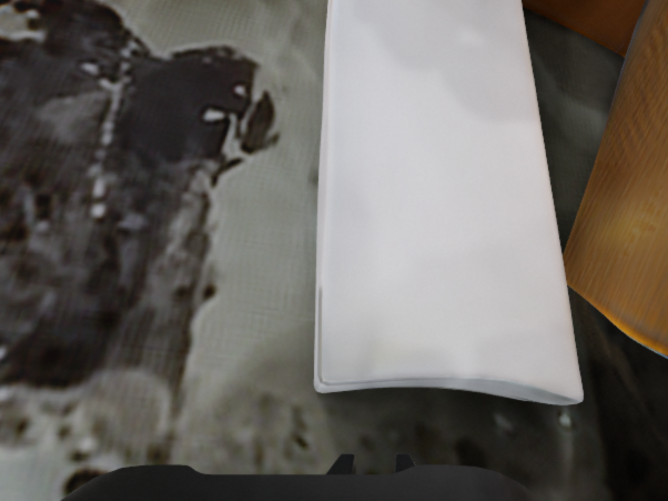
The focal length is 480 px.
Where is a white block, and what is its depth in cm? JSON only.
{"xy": [437, 276], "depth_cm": 16.8}
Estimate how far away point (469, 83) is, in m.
0.21
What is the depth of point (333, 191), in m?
0.17
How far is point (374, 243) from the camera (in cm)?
16.7
